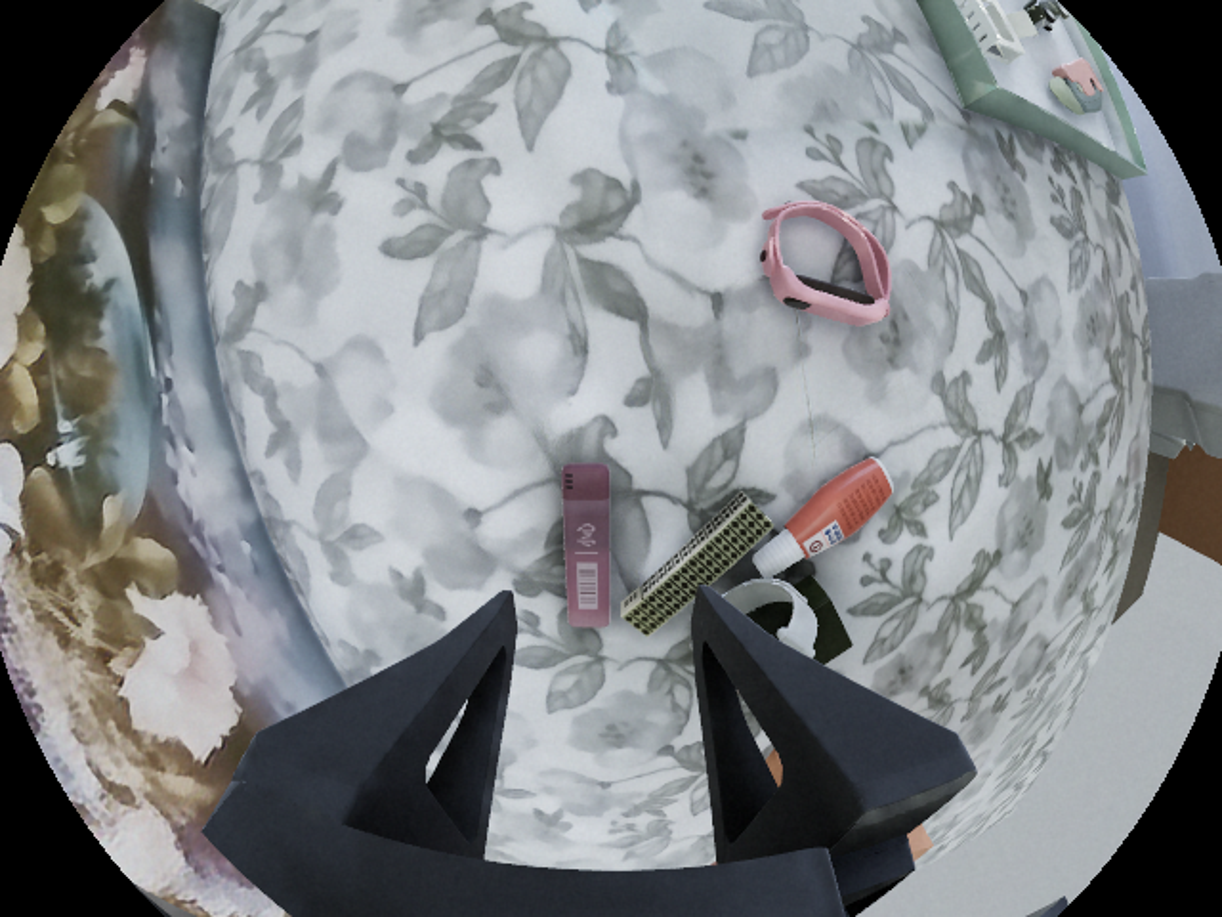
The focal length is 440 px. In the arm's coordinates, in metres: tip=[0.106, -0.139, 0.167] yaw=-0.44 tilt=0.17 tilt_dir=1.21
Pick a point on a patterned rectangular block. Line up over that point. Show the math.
Patterned rectangular block: pixel (739, 511)
Spot straight below the gripper: (608, 505)
Gap right in the image ≈ 0.056 m
Gap up in the image ≈ 0.001 m
Image right, in the arm's axes = (cos(yaw), sin(yaw)) = (cos(-0.44), sin(-0.44)) = (0.905, -0.426)
Image up, in the arm's axes = (-sin(yaw), cos(yaw)) = (0.426, 0.905)
Move = gap right × image right + gap up × image up = 0.056 × (0.905, -0.426) + 0.001 × (0.426, 0.905) = (0.051, -0.023) m
Goal = tip + move = (0.106, -0.139) + (0.051, -0.023) = (0.157, -0.162) m
Length of the move = √(0.051² + (-0.023)²) = 0.056 m
Lined up before the move (within 0.02 m)? 0.056 ≥ 0.02, so no
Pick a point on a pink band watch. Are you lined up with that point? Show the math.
Pink band watch: pixel (783, 287)
Spot straight below the gripper: (608, 505)
Gap right in the image ≈ 0.068 m
Gap up in the image ≈ 0.095 m
Image right, in the arm's axes = (cos(yaw), sin(yaw)) = (cos(-0.44), sin(-0.44)) = (0.905, -0.426)
Image up, in the arm's axes = (-sin(yaw), cos(yaw)) = (0.426, 0.905)
Move = gap right × image right + gap up × image up = 0.068 × (0.905, -0.426) + 0.095 × (0.426, 0.905) = (0.102, 0.057) m
Goal = tip + move = (0.106, -0.139) + (0.102, 0.057) = (0.208, -0.082) m
Length of the move = √(0.102² + 0.057²) = 0.117 m
Lined up (within 0.02 m)? 0.117 ≥ 0.02, so no
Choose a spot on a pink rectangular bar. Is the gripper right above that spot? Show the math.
Pink rectangular bar: pixel (583, 570)
Spot straight below the gripper: (608, 505)
Gap right in the image ≈ -0.010 m
Gap up in the image ≈ -0.030 m
Image right, in the arm's axes = (cos(yaw), sin(yaw)) = (cos(-0.44), sin(-0.44)) = (0.905, -0.426)
Image up, in the arm's axes = (-sin(yaw), cos(yaw)) = (0.426, 0.905)
Move = gap right × image right + gap up × image up = -0.010 × (0.905, -0.426) + (-0.030) × (0.426, 0.905) = (-0.022, -0.023) m
Goal = tip + move = (0.106, -0.139) + (-0.022, -0.023) = (0.084, -0.162) m
Length of the move = √((-0.022)² + (-0.023)²) = 0.032 m
Lined up (within 0.02 m)? 0.032 ≥ 0.02, so no
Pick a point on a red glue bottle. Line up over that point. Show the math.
Red glue bottle: pixel (852, 509)
Spot straight below the gripper: (608, 505)
Gap right in the image ≈ 0.111 m
Gap up in the image ≈ 0.002 m
Image right, in the arm's axes = (cos(yaw), sin(yaw)) = (cos(-0.44), sin(-0.44)) = (0.905, -0.426)
Image up, in the arm's axes = (-sin(yaw), cos(yaw)) = (0.426, 0.905)
Move = gap right × image right + gap up × image up = 0.111 × (0.905, -0.426) + 0.002 × (0.426, 0.905) = (0.101, -0.045) m
Goal = tip + move = (0.106, -0.139) + (0.101, -0.045) = (0.207, -0.184) m
Length of the move = √(0.101² + (-0.045)²) = 0.111 m
Lined up before the move (within 0.02 m)? 0.111 ≥ 0.02, so no
